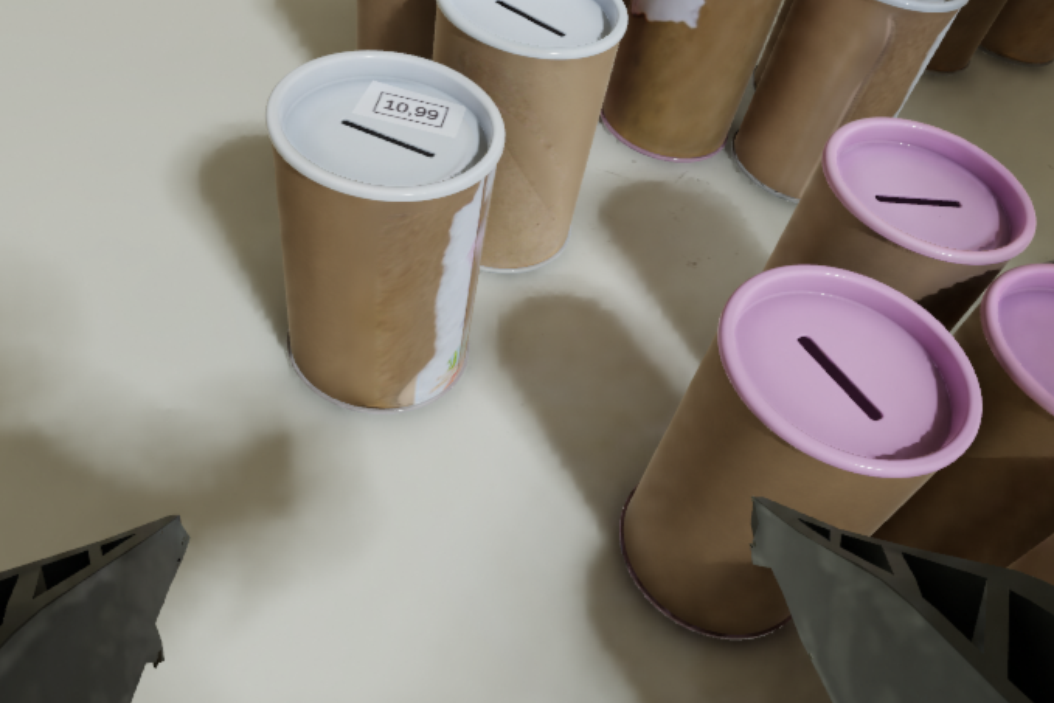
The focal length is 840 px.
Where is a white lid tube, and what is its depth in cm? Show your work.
Position in the image: (368, 286)
Edge pixels: (284, 276), (474, 293)
Apparent span = sqrt((474 - 284)^2 + (293 - 276)^2) = 191 px
Physical span: about 6.5 cm
Depth = focal length * physical span / apparent span = 840 * 6.5 / 191 = 28.6 cm
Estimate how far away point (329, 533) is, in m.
0.29
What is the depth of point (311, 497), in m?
0.30
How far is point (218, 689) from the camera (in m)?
0.25
